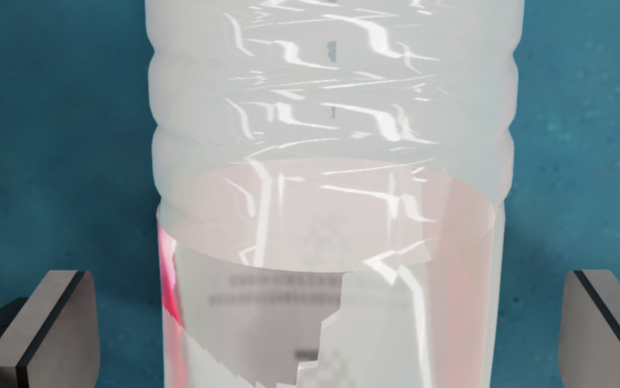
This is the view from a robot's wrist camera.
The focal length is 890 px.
Along the camera's viewing axis, the spot at x=219, y=361 is 0.147 meters out.
In this image, the depth of the spot at x=256, y=380 is roughly 0.144 meters.
The camera is separated from the spot at x=182, y=250 by 0.146 meters.
The camera's distance to the spot at x=265, y=329 comes out to 0.140 meters.
A string stretched from the spot at x=182, y=250 to the spot at x=256, y=380 would measure 0.024 meters.
The image puts the spot at x=320, y=293 at a depth of 0.136 meters.
Along the camera's viewing axis, the spot at x=573, y=307 is 0.155 meters out.
The spot at x=320, y=293 lies at a distance from the spot at x=265, y=329 of about 0.011 meters.
